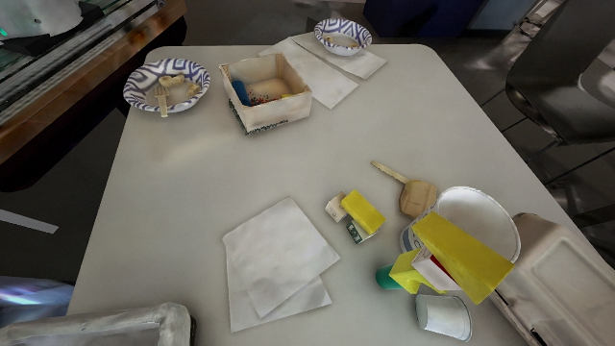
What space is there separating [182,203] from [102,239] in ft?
0.343

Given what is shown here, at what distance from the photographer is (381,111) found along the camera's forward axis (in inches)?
18.31

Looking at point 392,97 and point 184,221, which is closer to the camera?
point 184,221

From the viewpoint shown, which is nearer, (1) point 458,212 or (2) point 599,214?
(1) point 458,212

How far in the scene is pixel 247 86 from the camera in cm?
45.7

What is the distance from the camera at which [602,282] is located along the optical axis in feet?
0.803

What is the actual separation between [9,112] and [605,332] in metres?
0.866

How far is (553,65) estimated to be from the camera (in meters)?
1.048

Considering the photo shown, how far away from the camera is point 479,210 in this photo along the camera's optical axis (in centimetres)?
25.8

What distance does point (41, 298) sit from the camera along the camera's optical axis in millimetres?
552

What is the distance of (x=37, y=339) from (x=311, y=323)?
0.259 meters

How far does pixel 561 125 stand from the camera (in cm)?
93.1

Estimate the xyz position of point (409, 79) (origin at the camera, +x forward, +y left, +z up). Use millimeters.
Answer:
(536, -261, 239)

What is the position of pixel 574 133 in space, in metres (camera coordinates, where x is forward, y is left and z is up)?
(0.900, -1.141, 0.171)

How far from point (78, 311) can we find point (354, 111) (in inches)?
20.39

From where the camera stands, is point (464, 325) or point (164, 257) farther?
point (164, 257)

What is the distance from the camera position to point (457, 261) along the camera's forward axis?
149 mm
